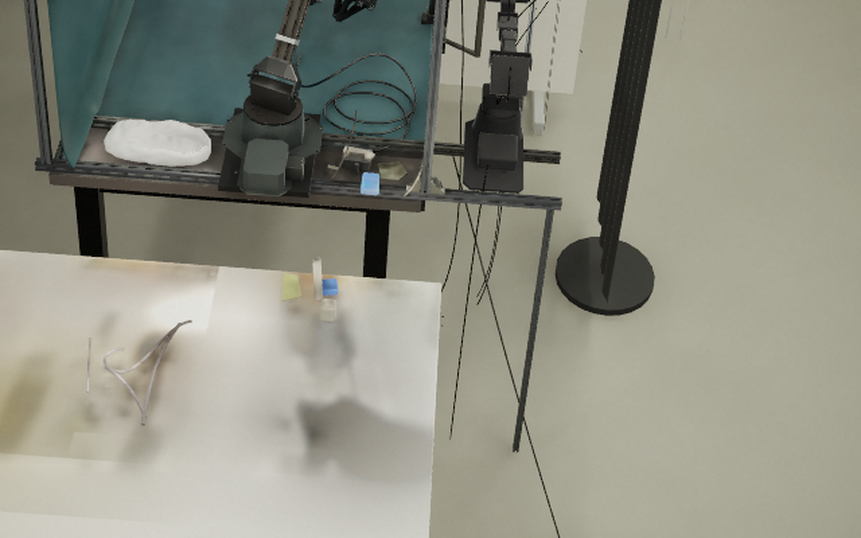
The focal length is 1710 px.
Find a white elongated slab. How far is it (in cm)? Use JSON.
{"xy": [182, 140], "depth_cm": 350.6}
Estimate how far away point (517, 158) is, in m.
3.591
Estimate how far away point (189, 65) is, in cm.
379.7
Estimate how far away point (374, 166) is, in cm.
357.1
